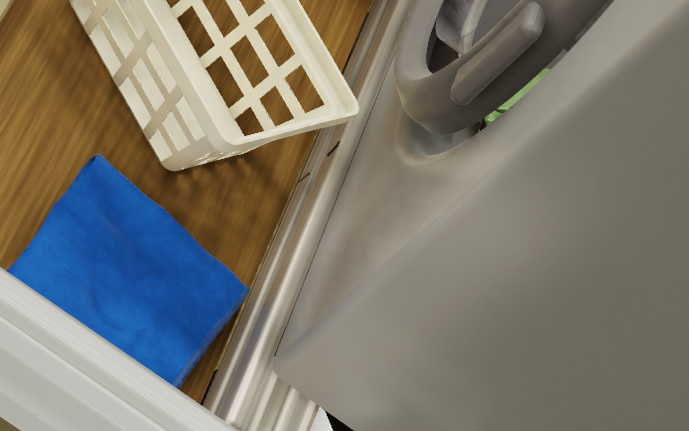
### Say the depth of pixel 111,215.
a. 4 feet
b. 8 feet
c. 31 feet
d. 16 feet
a

### What's the straight distance from pixel 111,215 over to pixel 646,206? Roughly is fine.
1 foot

### Is it the case that pixel 204,277 is closer to the camera than pixel 353,46?
a. Yes
b. No
a

